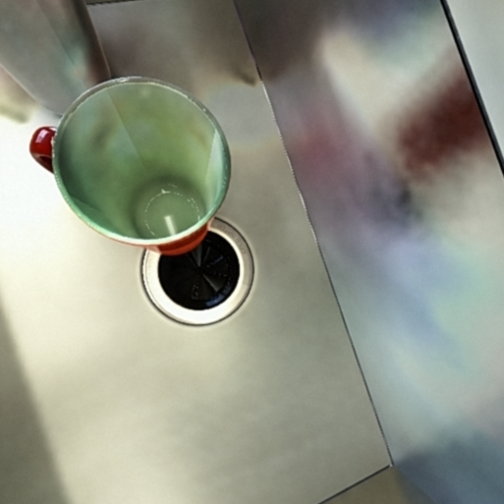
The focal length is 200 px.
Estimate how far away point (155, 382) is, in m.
0.200
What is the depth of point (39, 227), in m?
0.193
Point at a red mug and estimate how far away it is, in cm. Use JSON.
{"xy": [172, 168], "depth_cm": 18.3}
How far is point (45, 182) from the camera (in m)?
0.196
